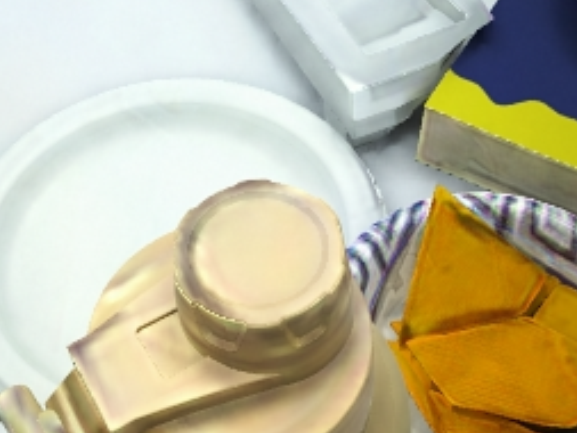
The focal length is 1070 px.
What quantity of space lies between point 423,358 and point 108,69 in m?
0.269

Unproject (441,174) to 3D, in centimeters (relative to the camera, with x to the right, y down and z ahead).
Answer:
(8.1, -2.3, 57.9)

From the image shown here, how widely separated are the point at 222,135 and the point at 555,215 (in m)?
0.188

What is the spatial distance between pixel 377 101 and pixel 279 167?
0.068m

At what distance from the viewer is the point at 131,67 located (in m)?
0.638

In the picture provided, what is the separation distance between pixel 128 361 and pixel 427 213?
292 mm

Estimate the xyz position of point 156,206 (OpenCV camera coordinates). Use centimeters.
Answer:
(-7.1, -0.5, 57.4)

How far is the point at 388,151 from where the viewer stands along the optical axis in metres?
0.590

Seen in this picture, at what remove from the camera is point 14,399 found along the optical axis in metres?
0.260

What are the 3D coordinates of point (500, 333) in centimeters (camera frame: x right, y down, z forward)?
(9.6, 5.3, 50.2)

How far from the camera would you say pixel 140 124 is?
0.604 meters

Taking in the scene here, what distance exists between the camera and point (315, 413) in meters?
0.246

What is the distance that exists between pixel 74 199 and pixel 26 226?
3.0 cm

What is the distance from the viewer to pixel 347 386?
0.251 m

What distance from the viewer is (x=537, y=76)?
21.91 inches

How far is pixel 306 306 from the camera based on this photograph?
9.12 inches

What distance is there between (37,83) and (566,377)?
0.345m

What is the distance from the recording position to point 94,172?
23.22 inches
